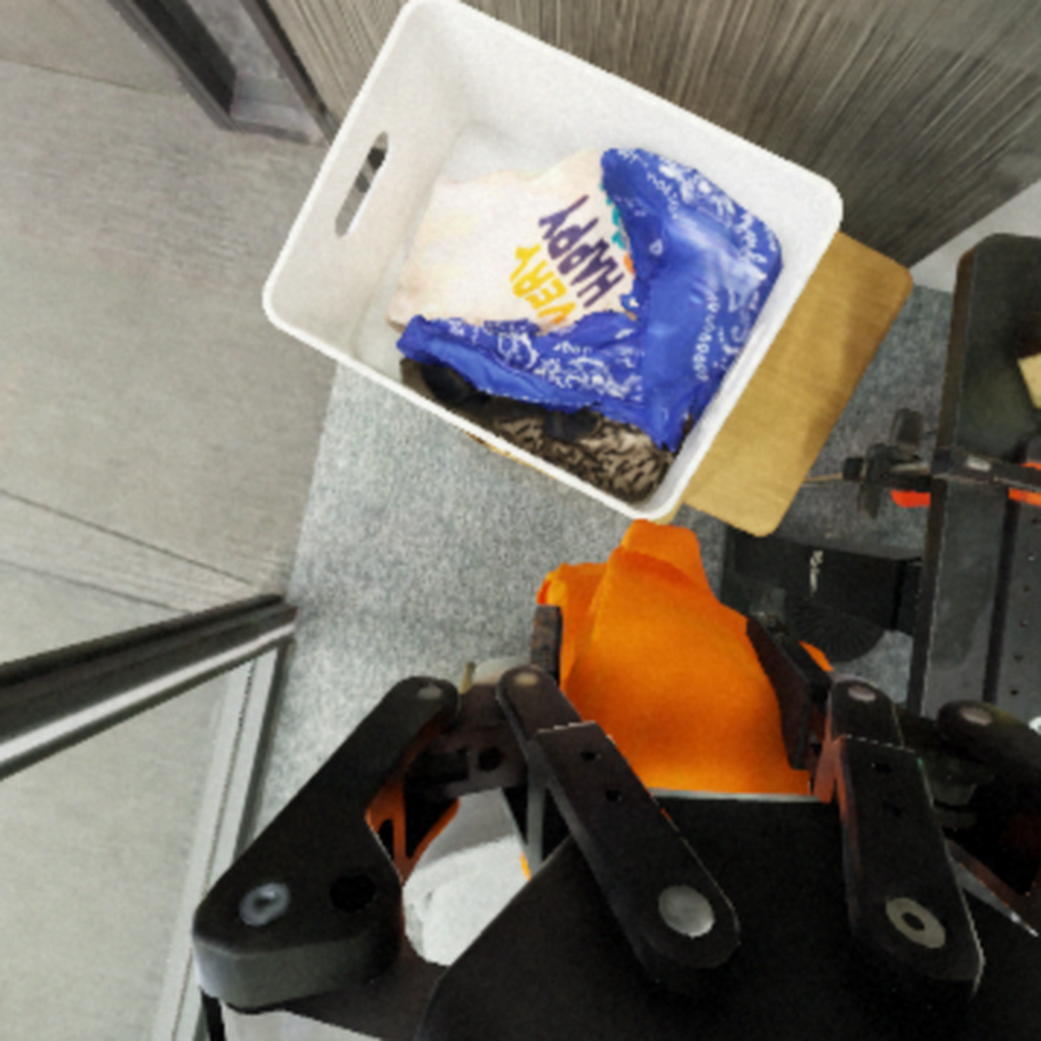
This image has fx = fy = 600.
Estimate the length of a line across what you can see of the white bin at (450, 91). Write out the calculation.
True size: about 40.1 cm
Opposite edges: (333, 143), (757, 364)
Size in pixels = sqrt((757 - 333)^2 + (364 - 143)^2) = 478 px
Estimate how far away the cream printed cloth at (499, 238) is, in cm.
52.9
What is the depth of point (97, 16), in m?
1.096
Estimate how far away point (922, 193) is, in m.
0.733
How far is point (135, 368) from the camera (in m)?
1.335
